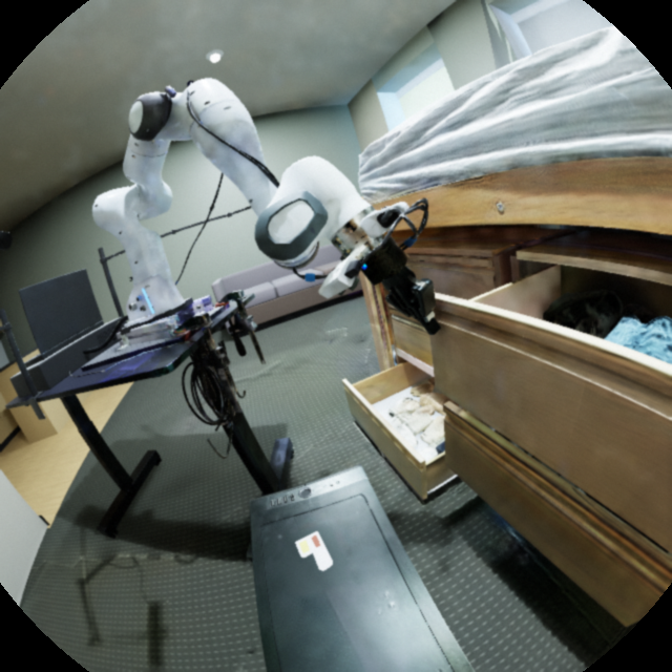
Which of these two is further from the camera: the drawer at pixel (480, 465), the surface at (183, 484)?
The surface at (183, 484).
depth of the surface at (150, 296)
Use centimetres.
64.8 cm.
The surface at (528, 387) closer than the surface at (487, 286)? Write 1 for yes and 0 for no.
1
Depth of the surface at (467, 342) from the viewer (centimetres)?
41.2 cm.
